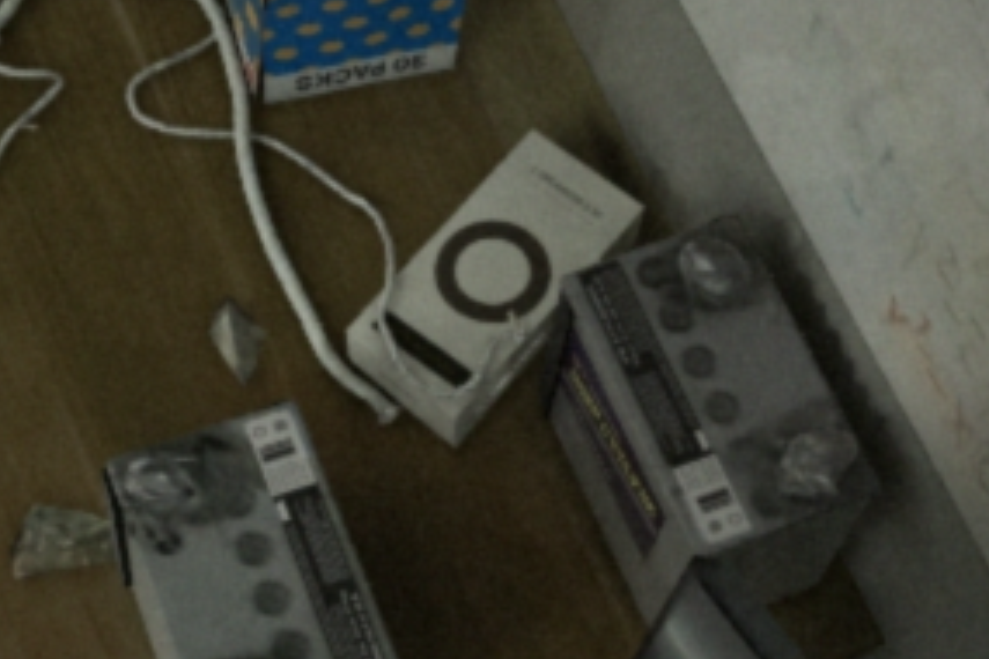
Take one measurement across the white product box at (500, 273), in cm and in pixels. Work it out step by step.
Real span: about 24.2 cm
Endpoints: (395, 395), (591, 170)
Span in the image = sqrt((591 - 395)^2 + (395 - 170)^2) = 298 px
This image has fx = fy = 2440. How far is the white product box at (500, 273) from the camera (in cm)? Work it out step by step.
Depth = focal length * real span / span in the image = 2440 * 24.2 / 298 = 198.1 cm
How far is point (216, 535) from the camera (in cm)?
165.0
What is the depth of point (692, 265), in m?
1.705
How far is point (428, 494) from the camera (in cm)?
187.9
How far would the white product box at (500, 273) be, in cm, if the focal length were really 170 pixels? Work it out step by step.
Depth = focal length * real span / span in the image = 170 * 24.2 / 298 = 13.8 cm
